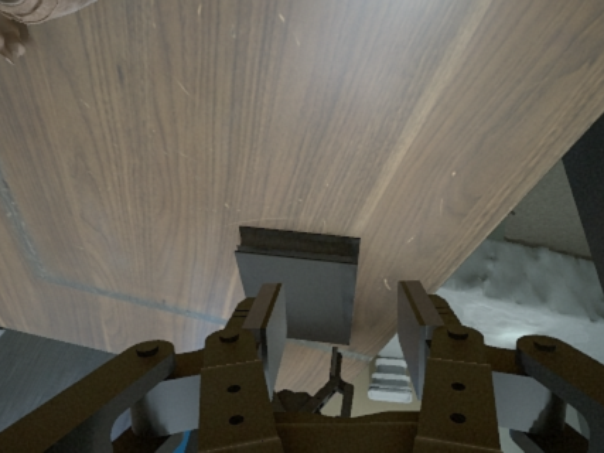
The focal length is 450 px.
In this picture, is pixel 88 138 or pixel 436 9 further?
pixel 88 138

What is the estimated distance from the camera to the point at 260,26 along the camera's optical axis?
0.294 meters

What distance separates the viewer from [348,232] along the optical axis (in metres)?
0.440

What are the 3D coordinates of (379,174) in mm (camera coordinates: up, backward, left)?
(43, -376, -65)

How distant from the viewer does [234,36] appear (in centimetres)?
30.3

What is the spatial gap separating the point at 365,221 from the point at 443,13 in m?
0.200

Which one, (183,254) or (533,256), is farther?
(533,256)

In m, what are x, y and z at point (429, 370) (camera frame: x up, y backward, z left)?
(-0.027, -0.085, -0.024)

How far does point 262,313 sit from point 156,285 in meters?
0.485

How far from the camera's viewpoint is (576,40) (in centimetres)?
26.7

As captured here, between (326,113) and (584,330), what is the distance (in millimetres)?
1582

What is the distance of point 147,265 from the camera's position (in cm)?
54.6

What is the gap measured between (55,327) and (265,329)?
735 mm

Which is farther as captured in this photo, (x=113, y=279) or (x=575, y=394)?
(x=113, y=279)

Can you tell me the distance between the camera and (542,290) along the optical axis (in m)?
1.529

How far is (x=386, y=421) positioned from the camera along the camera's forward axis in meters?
0.083

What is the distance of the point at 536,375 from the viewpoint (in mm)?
96

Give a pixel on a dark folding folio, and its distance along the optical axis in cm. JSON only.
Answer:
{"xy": [321, 316], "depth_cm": 52.2}
